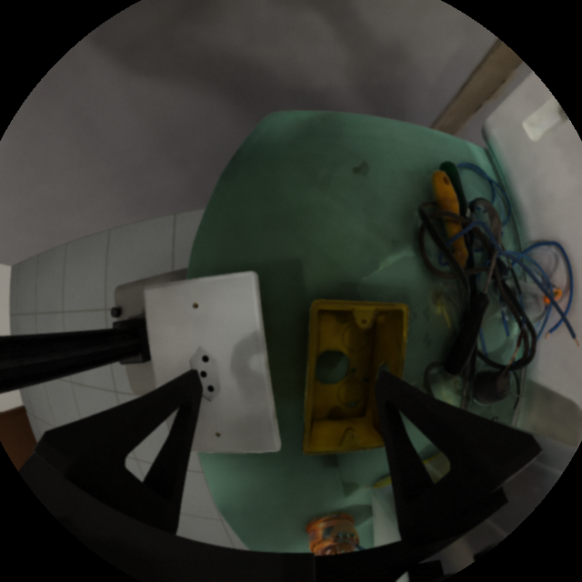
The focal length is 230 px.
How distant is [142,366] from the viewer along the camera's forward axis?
704 millimetres

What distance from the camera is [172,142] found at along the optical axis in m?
0.50

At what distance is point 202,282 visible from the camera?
0.13m

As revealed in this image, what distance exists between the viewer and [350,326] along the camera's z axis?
0.18 meters

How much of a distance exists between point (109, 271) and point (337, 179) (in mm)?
1251

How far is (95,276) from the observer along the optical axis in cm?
92.2

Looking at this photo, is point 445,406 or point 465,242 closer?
point 445,406

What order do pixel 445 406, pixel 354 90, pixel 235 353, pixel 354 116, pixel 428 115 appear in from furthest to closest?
pixel 428 115 → pixel 354 90 → pixel 354 116 → pixel 235 353 → pixel 445 406

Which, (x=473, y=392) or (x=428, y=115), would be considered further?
(x=428, y=115)

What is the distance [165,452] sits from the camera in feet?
0.22

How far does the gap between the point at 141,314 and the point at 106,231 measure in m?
0.67

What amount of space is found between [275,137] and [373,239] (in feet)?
0.46

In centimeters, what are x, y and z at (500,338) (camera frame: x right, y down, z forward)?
(25.1, 5.7, 18.3)

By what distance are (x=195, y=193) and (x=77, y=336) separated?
70.1cm

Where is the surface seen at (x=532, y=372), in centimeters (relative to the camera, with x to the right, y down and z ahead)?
(30.3, 10.2, 15.1)

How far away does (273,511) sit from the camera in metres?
0.16

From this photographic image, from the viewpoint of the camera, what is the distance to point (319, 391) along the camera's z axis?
171 mm
